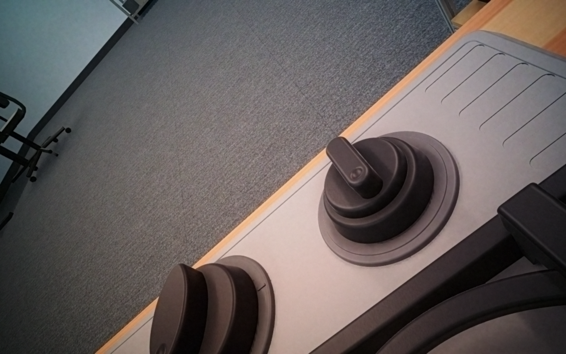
Query: Depth comparison between point (x=137, y=305) and the knob near (x=361, y=204): which is farther?
Result: Point (x=137, y=305) is the more distant one.
Query: how far past point (x=132, y=347) is point (x=335, y=82), depth-wise
Result: By about 39.3 in.
Query: Along the viewing direction, how far away is point (x=217, y=218)?
Result: The depth is 47.3 in.
Query: how far away is point (x=231, y=165) from the camera in this shot
Result: It's about 52.0 in away.
Query: Let me know the depth of point (x=256, y=192).
Result: Its depth is about 44.8 in.
Query: If I'm looking through this camera, how far away is point (x=335, y=34)?
Result: I'd say 52.3 in.
